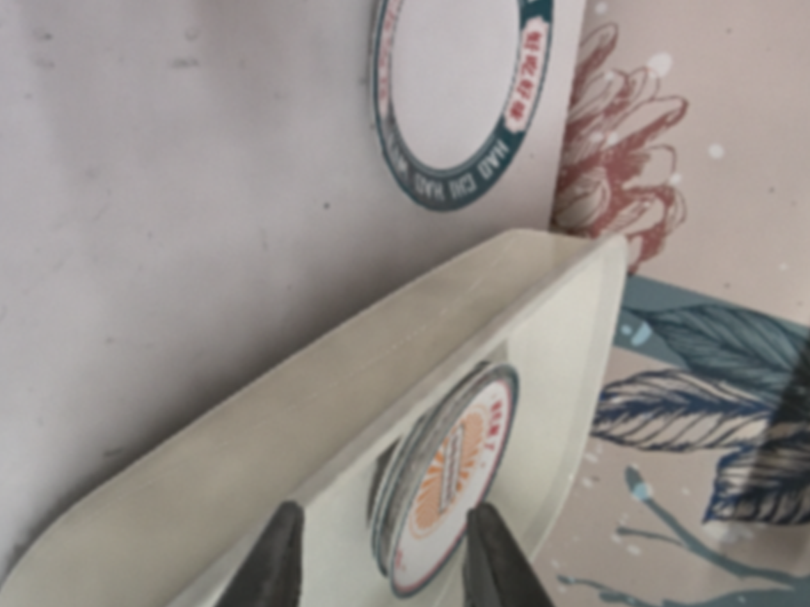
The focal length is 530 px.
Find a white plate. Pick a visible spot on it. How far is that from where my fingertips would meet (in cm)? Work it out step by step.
Where the fingertips would meet: pixel (383, 531), depth ≈ 9.3 cm
White plate: pixel (433, 493), depth ≈ 40.9 cm
Ahead = object depth − fingertip depth = 40.9 − 9.3 = 31.6 cm
Right of the fingertips ≈ 3.1 cm
Down from the fingertips ≈ 14.5 cm
Straight-line distance = √(ahead² + right² + down²) = √(31.6² + 3.1² + 14.5²) = 34.9 cm
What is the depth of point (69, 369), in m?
0.19
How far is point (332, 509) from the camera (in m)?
0.35
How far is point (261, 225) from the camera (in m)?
0.24
